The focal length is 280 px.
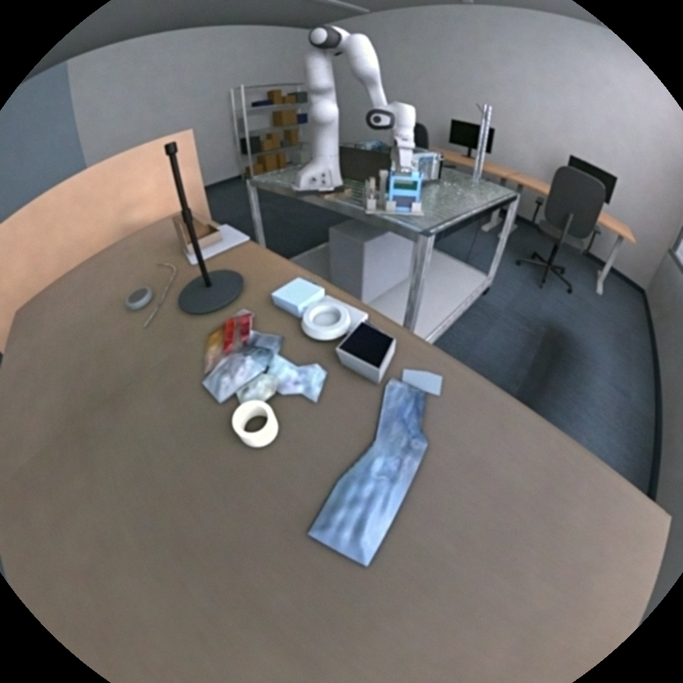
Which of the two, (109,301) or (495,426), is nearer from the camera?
(495,426)

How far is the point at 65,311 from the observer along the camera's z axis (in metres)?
0.74

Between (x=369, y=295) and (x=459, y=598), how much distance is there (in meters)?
1.50

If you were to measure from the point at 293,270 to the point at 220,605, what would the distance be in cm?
82.0

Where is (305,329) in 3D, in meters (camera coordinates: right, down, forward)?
(-0.078, -0.025, 0.616)

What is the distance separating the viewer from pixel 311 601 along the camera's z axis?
0.28 metres

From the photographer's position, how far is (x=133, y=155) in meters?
0.95

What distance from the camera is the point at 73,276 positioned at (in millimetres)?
933

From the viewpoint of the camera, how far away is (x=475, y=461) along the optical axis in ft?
1.39

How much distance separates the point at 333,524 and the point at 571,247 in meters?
2.62

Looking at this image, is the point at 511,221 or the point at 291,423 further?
the point at 511,221

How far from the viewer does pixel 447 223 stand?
3.020 ft

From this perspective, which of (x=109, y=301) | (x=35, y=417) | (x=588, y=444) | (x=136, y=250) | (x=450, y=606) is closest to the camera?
(x=450, y=606)

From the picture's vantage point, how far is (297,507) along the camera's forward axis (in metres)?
0.38

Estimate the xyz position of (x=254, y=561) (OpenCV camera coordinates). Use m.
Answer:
(-0.128, 0.324, 0.317)

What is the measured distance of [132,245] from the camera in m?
1.06

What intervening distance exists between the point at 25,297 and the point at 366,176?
194.1 centimetres
